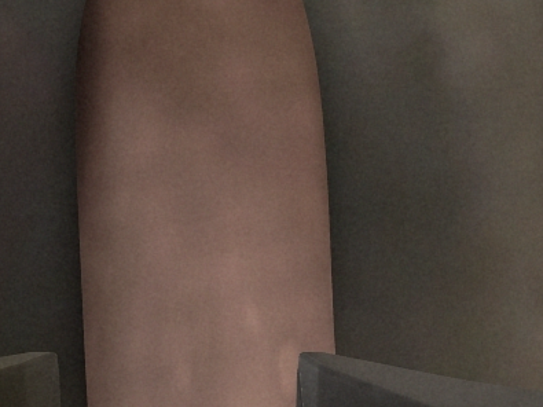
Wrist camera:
* **the point at (x=514, y=165) range from camera:** 155 mm
* **viewer distance to the point at (x=127, y=304):** 140 mm
* **Euclidean the point at (x=127, y=304)–the point at (x=348, y=288):** 33 mm
* **lens-to-point at (x=223, y=198) distance:** 142 mm
* **the point at (x=448, y=182) distance from lens:** 154 mm
* **the point at (x=296, y=189) depth from viewpoint:** 147 mm
